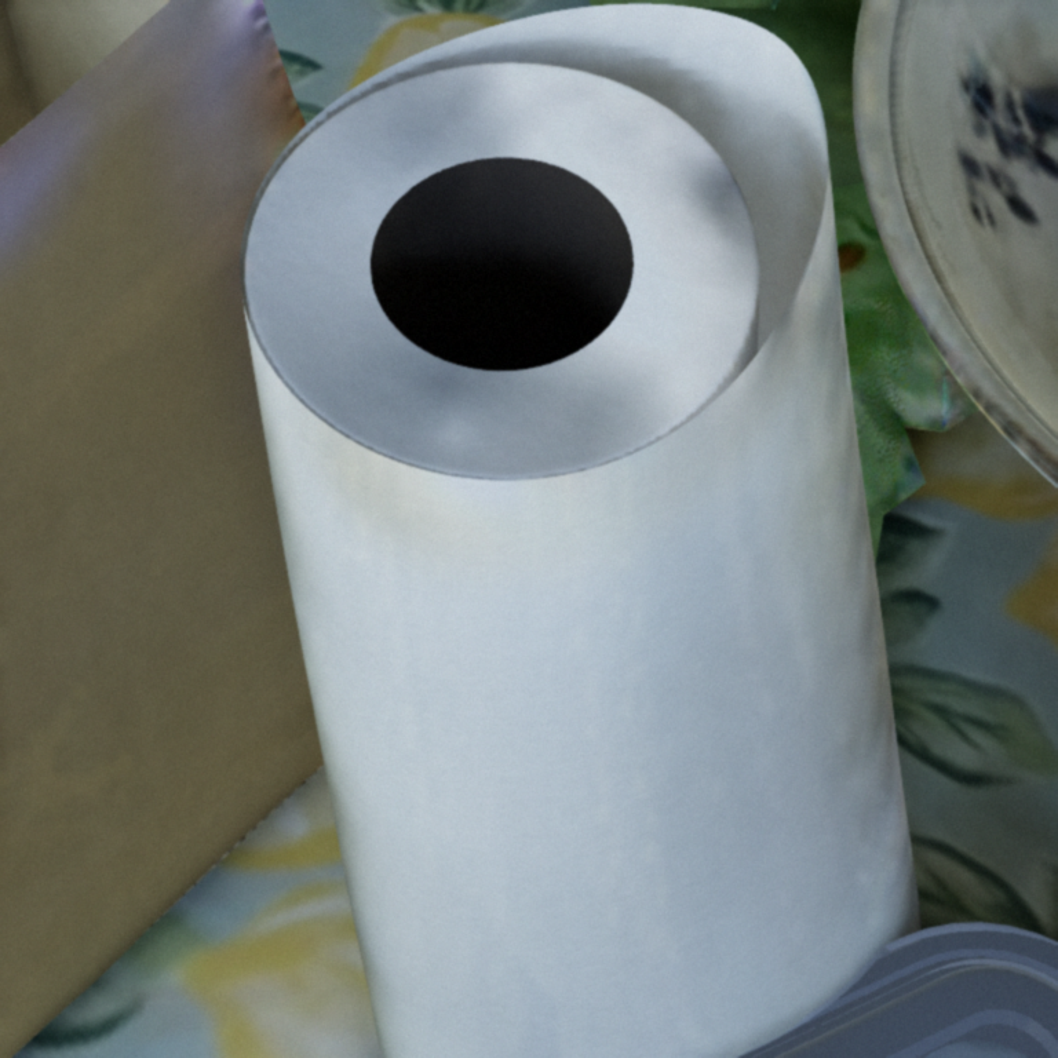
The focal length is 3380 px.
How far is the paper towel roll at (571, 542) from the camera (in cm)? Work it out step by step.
True span ≈ 11.1 cm
Endpoints: (288, 577), (866, 507)
Span in pixels = √((866 - 288)² + (577 - 507)²) = 582 px
Depth = focal length · true span / span in pixels = 3380 · 11.1 / 582 = 64.5 cm
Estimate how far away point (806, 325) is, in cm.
56.8
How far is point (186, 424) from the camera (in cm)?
65.6
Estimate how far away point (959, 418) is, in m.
0.854
